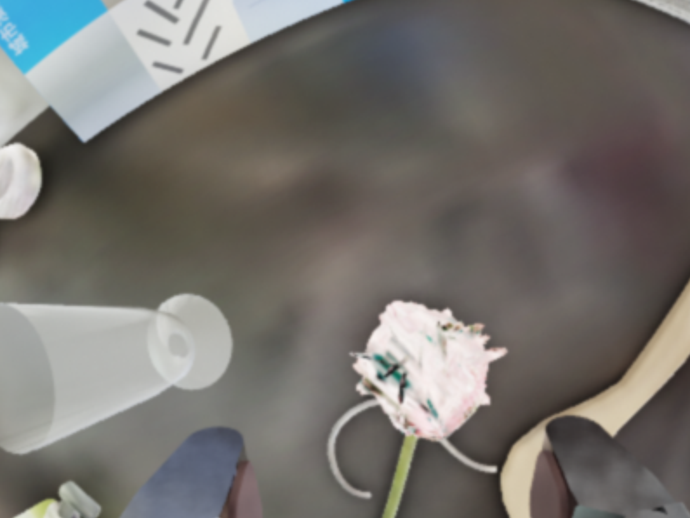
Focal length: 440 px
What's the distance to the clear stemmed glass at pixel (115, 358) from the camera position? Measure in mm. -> 130 millimetres
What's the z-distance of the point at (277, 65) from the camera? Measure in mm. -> 251 millimetres
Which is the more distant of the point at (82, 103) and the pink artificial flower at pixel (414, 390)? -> The point at (82, 103)
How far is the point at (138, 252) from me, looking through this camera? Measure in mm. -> 247 millimetres
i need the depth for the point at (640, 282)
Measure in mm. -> 222 millimetres
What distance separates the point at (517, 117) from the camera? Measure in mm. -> 237 millimetres
